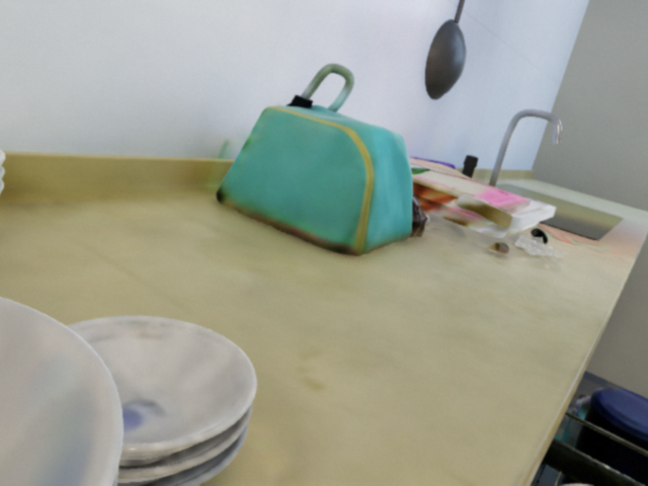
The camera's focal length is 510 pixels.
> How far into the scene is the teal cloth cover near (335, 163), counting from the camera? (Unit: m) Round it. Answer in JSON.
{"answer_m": 0.66}
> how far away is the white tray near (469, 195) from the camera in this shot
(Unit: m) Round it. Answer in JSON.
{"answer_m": 0.84}
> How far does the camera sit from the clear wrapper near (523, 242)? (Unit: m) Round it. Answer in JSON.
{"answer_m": 0.98}
